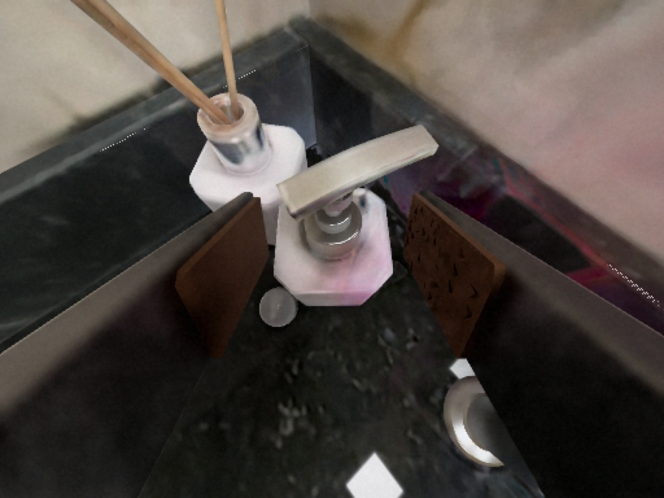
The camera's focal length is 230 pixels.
gripper pushed 2cm where it points... still short of the small round disc?
a) Yes
b) No
Answer: a
gripper pushed 20cm where it points... still short of the spot at pixel 340,138?
a) No
b) Yes
Answer: a
gripper pushed 19cm where it points... still short of the spot at pixel 323,53?
a) Yes
b) No
Answer: b
